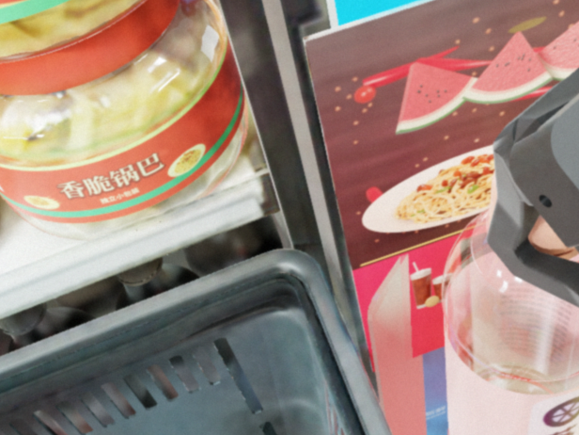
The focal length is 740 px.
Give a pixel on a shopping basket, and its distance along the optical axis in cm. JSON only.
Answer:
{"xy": [298, 365], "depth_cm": 46.3}

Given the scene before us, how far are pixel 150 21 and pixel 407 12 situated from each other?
0.542 feet

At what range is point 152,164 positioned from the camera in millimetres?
381

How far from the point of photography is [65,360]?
414 millimetres

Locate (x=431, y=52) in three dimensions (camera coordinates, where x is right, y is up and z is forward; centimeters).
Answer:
(5.0, 5.7, 25.3)

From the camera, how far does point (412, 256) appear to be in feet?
1.095

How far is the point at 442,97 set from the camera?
269 millimetres

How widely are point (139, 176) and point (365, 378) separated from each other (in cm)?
15.4

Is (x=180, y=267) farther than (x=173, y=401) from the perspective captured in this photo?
Yes

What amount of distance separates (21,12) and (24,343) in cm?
27.9

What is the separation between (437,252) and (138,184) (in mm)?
159

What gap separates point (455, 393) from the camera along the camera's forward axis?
0.287m

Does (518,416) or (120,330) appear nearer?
(518,416)

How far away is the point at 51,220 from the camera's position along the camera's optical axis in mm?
407

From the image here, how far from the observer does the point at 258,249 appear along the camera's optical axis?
58.7cm

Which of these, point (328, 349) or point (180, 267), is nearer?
point (328, 349)

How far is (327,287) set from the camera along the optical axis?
1.312 ft

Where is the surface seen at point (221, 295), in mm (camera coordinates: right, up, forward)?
(-38, -44, 418)
